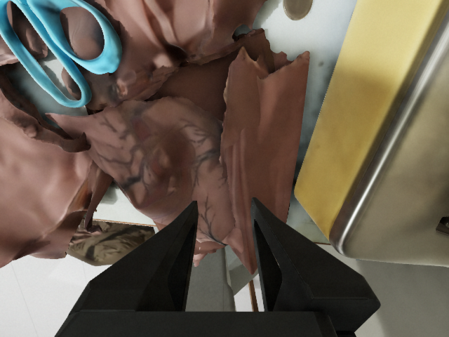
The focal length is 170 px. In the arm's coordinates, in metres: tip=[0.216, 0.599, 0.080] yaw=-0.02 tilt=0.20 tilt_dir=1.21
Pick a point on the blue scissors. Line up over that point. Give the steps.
Blue scissors: at (108, 62)
Going straight down, the gripper lands at: (220, 174)
Gap right in the image ≈ -0.083 m
Gap up in the image ≈ 0.097 m
Image right, in the arm's axes = (cos(yaw), sin(yaw)) = (cos(-0.02), sin(-0.02)) = (1.000, -0.020)
Image up, in the arm's axes = (-sin(yaw), cos(yaw)) = (0.020, 1.000)
Move = gap right · image right + gap up · image up = -0.083 · (1.000, -0.020) + 0.097 · (0.020, 1.000) = (-0.081, 0.099) m
New position = tip + move = (0.216, 0.599) + (-0.081, 0.099) = (0.135, 0.698) m
Length of the move = √((-0.081)² + 0.099²) = 0.128 m
Lined up before the move (within 0.02 m)? 0.128 ≥ 0.02, so no
